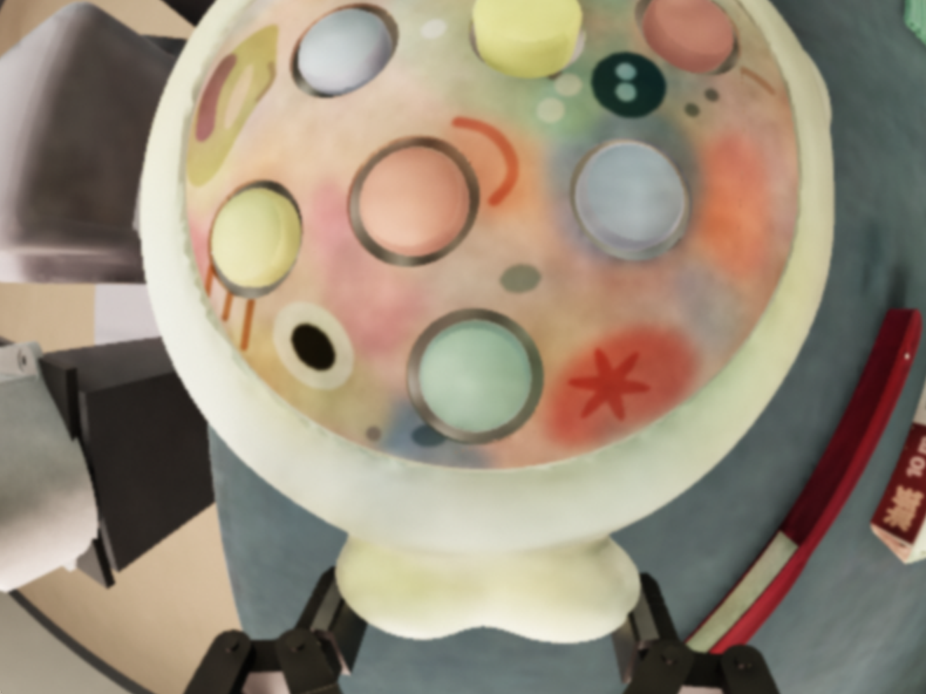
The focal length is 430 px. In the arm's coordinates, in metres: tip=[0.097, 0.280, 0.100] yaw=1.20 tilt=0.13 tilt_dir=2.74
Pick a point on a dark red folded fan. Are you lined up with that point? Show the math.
Dark red folded fan: pixel (757, 591)
Where the gripper would land: (493, 512)
Gap right in the image ≈ 0.131 m
Gap up in the image ≈ -0.050 m
Image right, in the arm's axes = (cos(yaw), sin(yaw)) = (cos(1.20), sin(1.20)) = (0.362, 0.932)
Image up, in the arm's axes = (-sin(yaw), cos(yaw)) = (-0.932, 0.362)
Move = gap right * image right + gap up * image up = 0.131 * (0.362, 0.932) + (-0.050) * (-0.932, 0.362) = (0.094, 0.104) m
Target = tip + move = (0.097, 0.280) + (0.094, 0.104) = (0.191, 0.384) m
Length of the move = sqrt(0.094^2 + 0.104^2) = 0.140 m
Lined up (within 0.02 m)? 0.140 >= 0.02, so no
